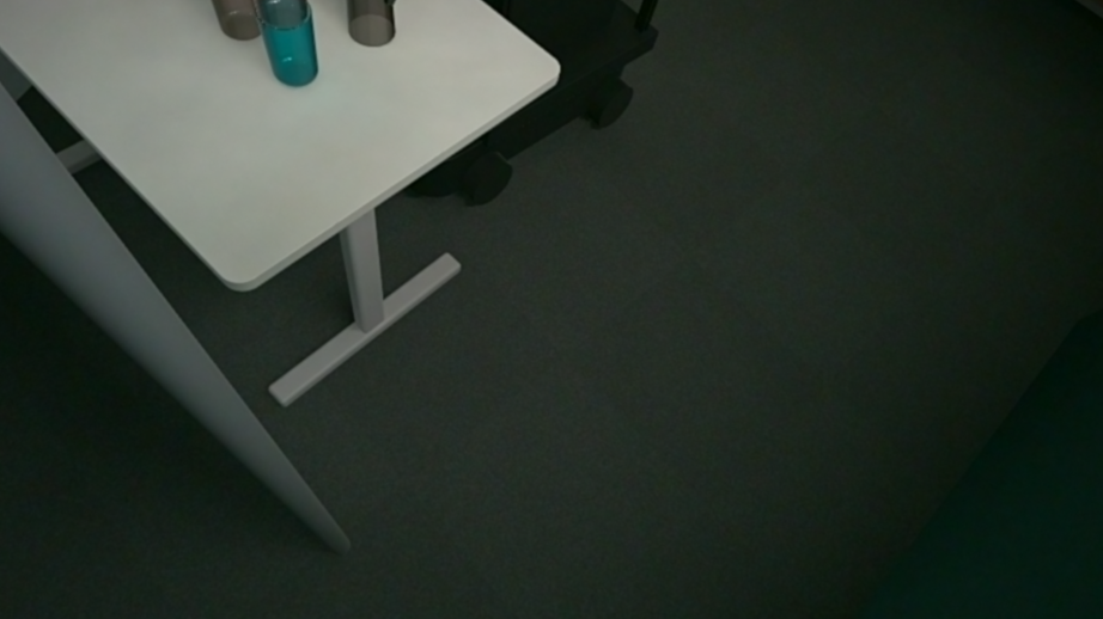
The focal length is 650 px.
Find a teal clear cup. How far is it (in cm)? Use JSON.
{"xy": [286, 49], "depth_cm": 84.3}
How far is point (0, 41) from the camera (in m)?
0.874
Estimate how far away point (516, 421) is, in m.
1.545
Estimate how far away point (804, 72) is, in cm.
222.0
